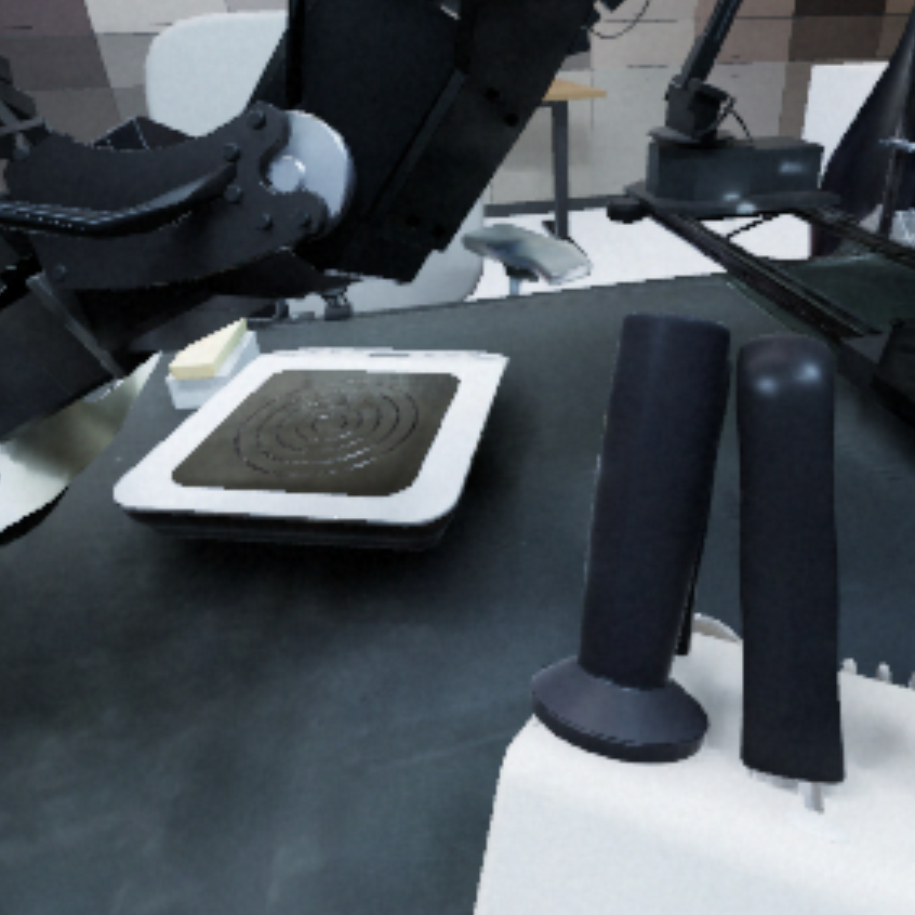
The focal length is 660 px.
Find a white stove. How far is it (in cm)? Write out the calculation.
Location: (274, 455)
Endpoints: (169, 435), (476, 452)
Size in pixels = √((476 − 169)² + (452 − 435)²) = 307 px
True size ≈ 15.5 cm
Depth = focal length × true size / size in pixels = 660 × 15.5 / 307 = 33.3 cm
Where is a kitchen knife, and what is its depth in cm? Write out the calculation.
Location: (793, 647)
Endpoints: (789, 334), (793, 778)
Size in pixels = √((793 − 789)² + (778 − 334)²) = 444 px
True size ≈ 5.3 cm
Depth = focal length × true size / size in pixels = 660 × 5.3 / 444 = 7.9 cm
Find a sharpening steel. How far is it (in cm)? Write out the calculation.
Location: (640, 462)
Endpoints: (616, 762), (640, 311)
Size in pixels = √((640 − 616)² + (762 − 311)²) = 452 px
True size ≈ 5.4 cm
Depth = focal length × true size / size in pixels = 660 × 5.4 / 452 = 7.9 cm
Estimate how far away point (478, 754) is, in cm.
21.6
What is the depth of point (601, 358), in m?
0.470
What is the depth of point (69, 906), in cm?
18.1
